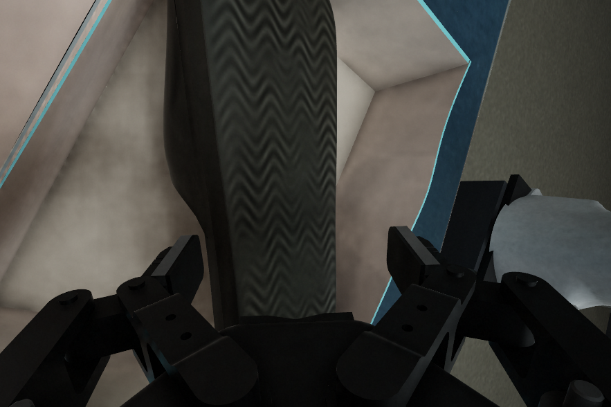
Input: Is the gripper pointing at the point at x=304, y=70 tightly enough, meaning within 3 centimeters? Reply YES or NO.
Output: NO.
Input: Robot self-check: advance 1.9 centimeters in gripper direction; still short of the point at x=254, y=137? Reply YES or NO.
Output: YES.
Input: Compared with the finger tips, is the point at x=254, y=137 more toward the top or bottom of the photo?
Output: Top.
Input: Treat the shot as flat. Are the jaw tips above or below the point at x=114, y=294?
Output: Above.
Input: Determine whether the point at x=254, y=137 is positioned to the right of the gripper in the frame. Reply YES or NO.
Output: NO.
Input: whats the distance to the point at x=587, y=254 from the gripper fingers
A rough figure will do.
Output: Approximately 41 centimeters.
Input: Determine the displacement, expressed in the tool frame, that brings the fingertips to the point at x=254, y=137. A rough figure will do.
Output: Left: 2 centimeters, up: 5 centimeters and forward: 3 centimeters.
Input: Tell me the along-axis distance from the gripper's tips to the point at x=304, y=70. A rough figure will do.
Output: Approximately 7 centimeters.
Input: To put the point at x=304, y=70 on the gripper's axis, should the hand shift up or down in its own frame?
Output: Up.
